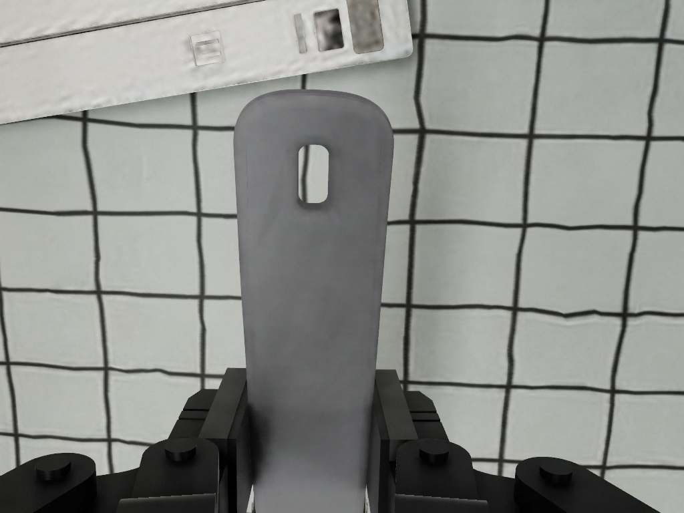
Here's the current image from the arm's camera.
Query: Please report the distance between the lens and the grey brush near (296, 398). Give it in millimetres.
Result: The camera is 132 millimetres from the grey brush near (296, 398).
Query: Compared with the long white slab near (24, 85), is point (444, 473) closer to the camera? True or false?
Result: True.
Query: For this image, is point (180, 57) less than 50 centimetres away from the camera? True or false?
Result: True.
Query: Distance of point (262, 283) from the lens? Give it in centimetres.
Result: 11.7 centimetres from the camera.
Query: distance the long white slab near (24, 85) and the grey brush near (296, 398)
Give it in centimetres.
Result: The distance is about 20.6 centimetres.
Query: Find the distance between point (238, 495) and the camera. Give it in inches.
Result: It's about 4.8 inches away.
